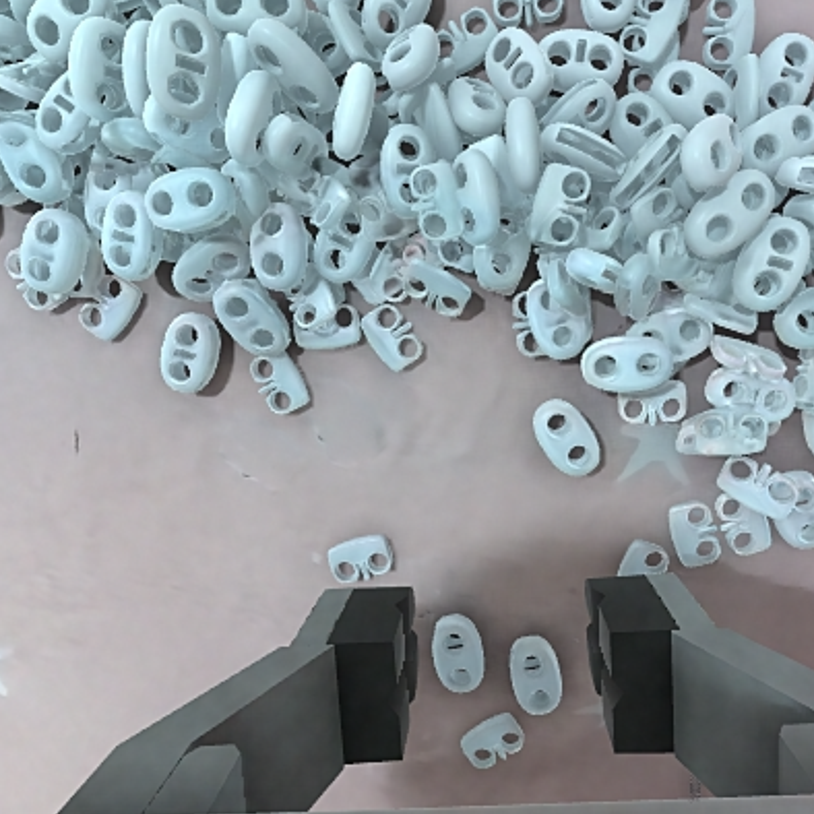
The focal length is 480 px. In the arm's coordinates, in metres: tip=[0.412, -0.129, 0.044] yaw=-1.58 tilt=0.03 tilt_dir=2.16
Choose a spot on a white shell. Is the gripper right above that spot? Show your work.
White shell: pixel (457, 678)
Going straight down, the gripper lands at: (499, 499)
Gap right in the picture ≈ -0.016 m
Gap up in the picture ≈ -0.052 m
Picture right, in the arm's axes = (cos(yaw), sin(yaw)) = (cos(-1.58), sin(-1.58)) = (-0.009, -1.000)
Picture up, in the arm's axes = (-sin(yaw), cos(yaw)) = (1.000, -0.009)
Move = gap right × picture right + gap up × picture up = -0.016 × (-0.009, -1.000) + (-0.052) × (1.000, -0.009) = (-0.052, 0.016) m
Goal = tip + move = (0.412, -0.129) + (-0.052, 0.016) = (0.360, -0.113) m
Distance to move = √((-0.052)² + 0.016²) = 0.054 m
Lined up (within 0.02 m)? 0.054 ≥ 0.02, so no
